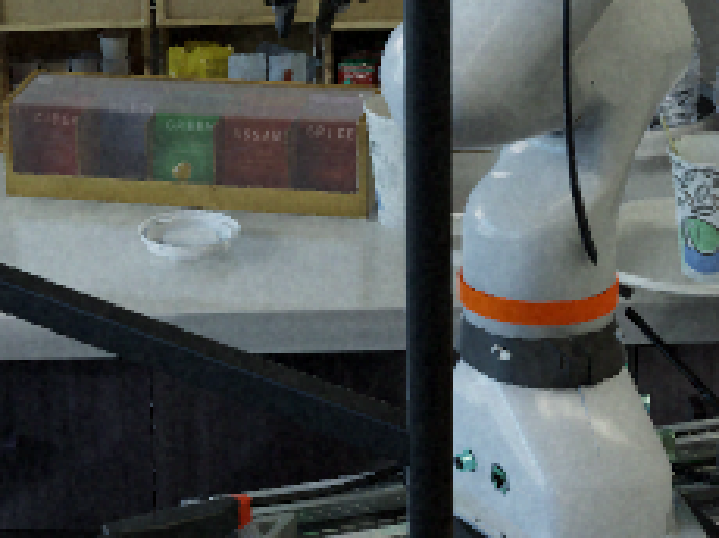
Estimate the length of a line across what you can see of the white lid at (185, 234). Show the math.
Physical span ≈ 8.8 cm
Edges: (141, 234), (236, 234)
Span in the image = 236 - 141 = 95 px
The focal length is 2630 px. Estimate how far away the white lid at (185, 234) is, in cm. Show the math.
Distance from the camera = focal length * physical span / span in the image = 2630 * 8.8 / 95 = 243.6 cm
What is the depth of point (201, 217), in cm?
246.8
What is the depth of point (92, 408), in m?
2.328
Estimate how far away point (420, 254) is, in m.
1.430
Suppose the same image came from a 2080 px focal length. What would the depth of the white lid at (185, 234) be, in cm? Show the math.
Distance from the camera = focal length * physical span / span in the image = 2080 * 8.8 / 95 = 192.7 cm
